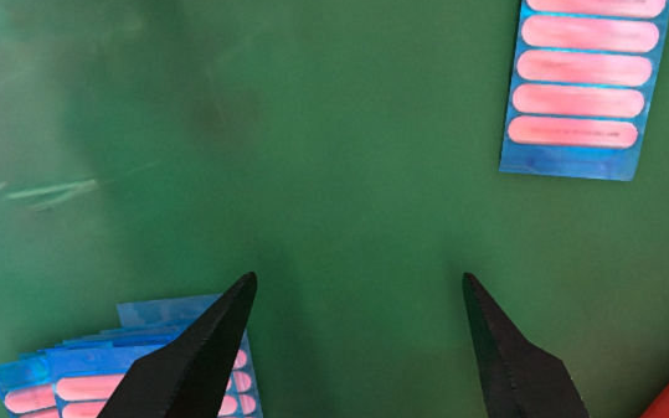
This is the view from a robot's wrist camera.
The point at (261,416) is further than the point at (224,365) by how much (m)? No need to be exact. roughly 0.07 metres
Work out how far the point at (147,387) is from the camera's viewpoint. In m, please. No need to be exact. roughly 0.07 metres
how far the point at (531,36) from the point at (523,129)
In m, please. No need to be exact. roughly 0.03 metres
Estimate, in the real 3D scene, the distance from the point at (119,305) to the point at (224,365). In m, please. No need to be exact. roughly 0.10 metres
Check whether the distance from the camera to the point at (119,305) is below 0.3 metres. (Y/N) Y
